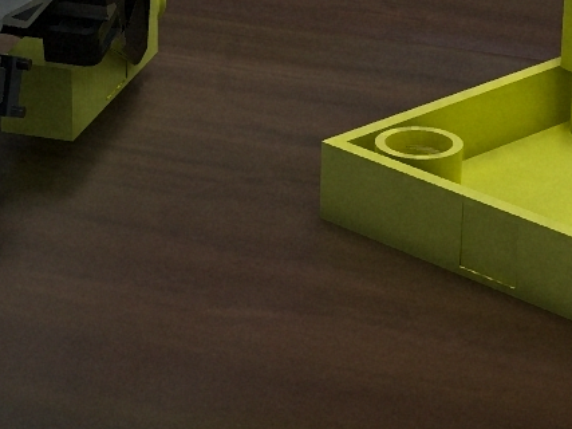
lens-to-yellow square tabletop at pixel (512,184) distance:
99.7 cm
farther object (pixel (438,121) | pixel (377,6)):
pixel (377,6)
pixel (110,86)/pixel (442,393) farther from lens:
pixel (110,86)
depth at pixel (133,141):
104.4 cm
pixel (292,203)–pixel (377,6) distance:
23.3 cm
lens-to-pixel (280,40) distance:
115.6 cm
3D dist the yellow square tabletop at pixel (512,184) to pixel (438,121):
3.6 cm
